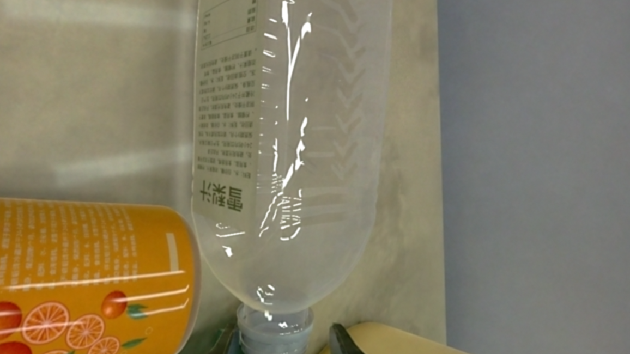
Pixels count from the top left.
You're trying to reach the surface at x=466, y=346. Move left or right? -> Right
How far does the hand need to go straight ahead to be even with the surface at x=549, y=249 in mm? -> About 206 mm
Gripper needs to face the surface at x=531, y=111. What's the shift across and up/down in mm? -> 277 mm right / 154 mm up
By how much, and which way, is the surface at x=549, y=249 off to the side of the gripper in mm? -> 308 mm right
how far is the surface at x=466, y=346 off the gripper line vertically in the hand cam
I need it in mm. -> 171 mm down
